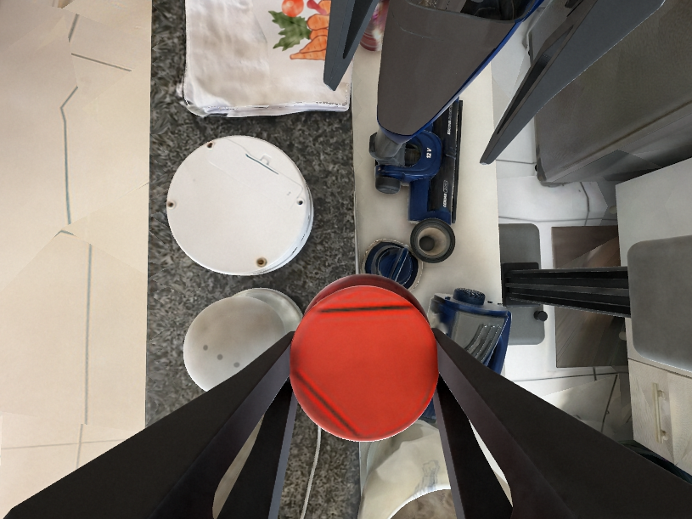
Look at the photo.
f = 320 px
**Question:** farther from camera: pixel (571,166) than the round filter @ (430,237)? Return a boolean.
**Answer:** True

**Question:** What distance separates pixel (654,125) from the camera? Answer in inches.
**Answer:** Roughly 32.1 inches.

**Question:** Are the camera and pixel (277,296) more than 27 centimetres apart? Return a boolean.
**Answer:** True

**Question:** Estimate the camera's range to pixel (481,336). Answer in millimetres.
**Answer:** Roughly 434 millimetres.

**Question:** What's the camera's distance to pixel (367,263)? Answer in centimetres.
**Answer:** Roughly 52.9 centimetres.

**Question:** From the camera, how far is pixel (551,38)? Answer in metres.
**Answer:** Roughly 0.150 metres.

